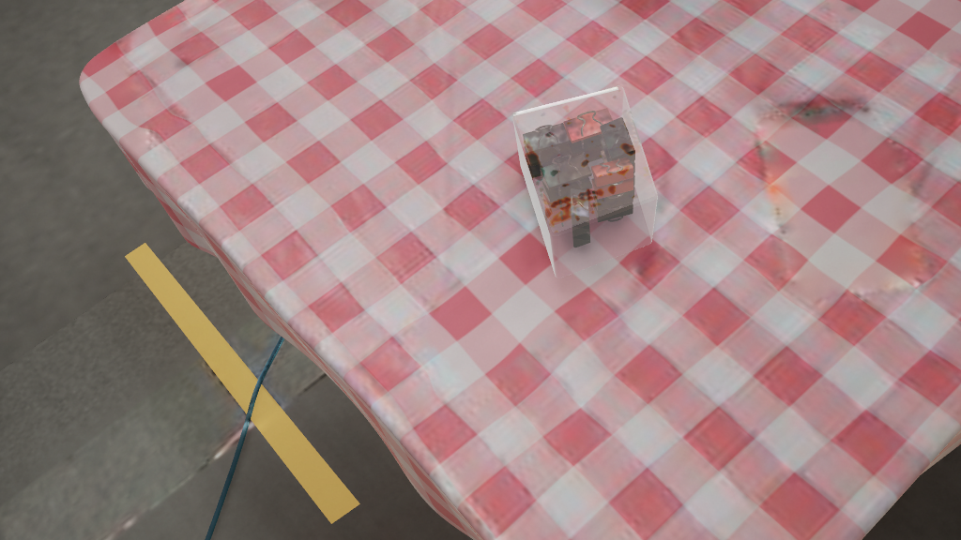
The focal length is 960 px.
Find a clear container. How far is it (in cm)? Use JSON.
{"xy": [599, 201], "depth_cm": 62.7}
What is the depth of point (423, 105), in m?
0.778
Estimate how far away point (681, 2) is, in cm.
81.0
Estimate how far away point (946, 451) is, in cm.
68.1
